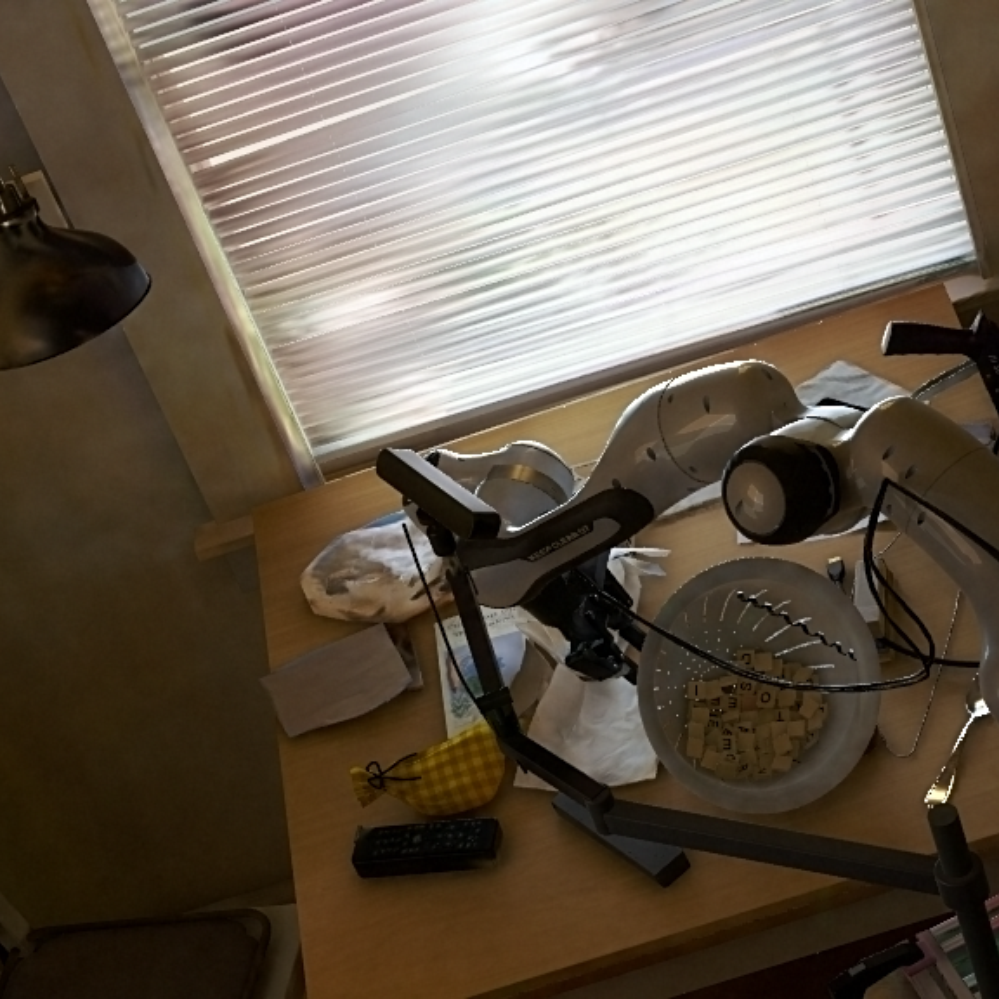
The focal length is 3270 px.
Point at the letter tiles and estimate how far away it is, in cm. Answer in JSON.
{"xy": [715, 737], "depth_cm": 349.4}
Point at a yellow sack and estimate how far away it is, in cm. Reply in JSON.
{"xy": [481, 765], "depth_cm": 356.7}
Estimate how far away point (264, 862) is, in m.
4.553
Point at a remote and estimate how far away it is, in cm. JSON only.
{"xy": [469, 854], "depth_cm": 349.8}
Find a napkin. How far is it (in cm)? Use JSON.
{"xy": [344, 668], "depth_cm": 380.7}
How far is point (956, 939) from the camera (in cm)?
319.0
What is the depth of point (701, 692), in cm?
351.5
